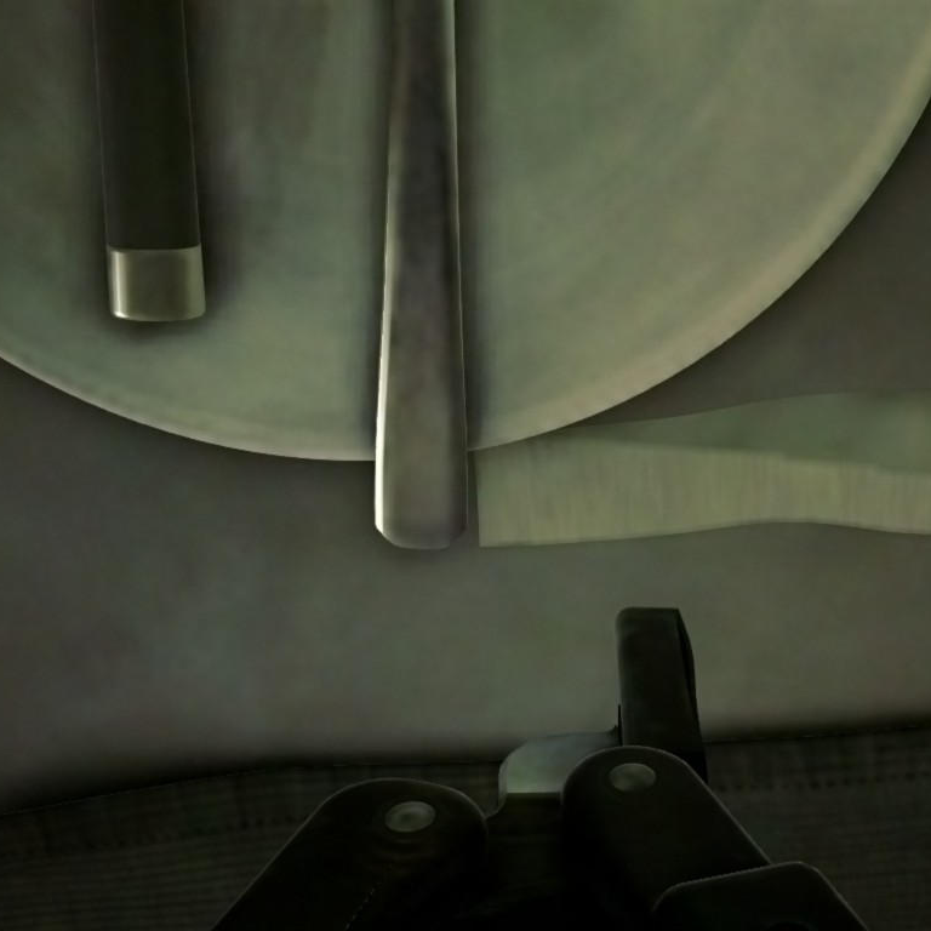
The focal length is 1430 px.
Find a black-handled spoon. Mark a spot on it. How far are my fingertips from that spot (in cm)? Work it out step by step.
Where the fingertips would meet: at (868, 674), depth ≈ 17.0 cm
Black-handled spoon: at (140, 115), depth ≈ 21.8 cm
Forward = object depth - fingertip depth = 21.8 - 17.0 = 4.8 cm
Right of the fingertips ≈ -10.1 cm
Down from the fingertips ≈ -7.8 cm
Distance = √(forward² + right² + down²) = √(4.8² + (-10.1)² + (-7.8)²) = 13.6 cm
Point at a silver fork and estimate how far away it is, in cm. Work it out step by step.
Position in the image: (420, 164)
Edge pixels: (383, 274), (460, 274)
Apparent span = 460 - 383 = 77 px
Real span ≈ 1.2 cm
Depth = focal length · real span / apparent span = 1430 · 1.2 / 77 = 22.3 cm
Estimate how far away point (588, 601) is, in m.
0.28
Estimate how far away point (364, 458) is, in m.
0.24
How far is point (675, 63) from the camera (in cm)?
23.0
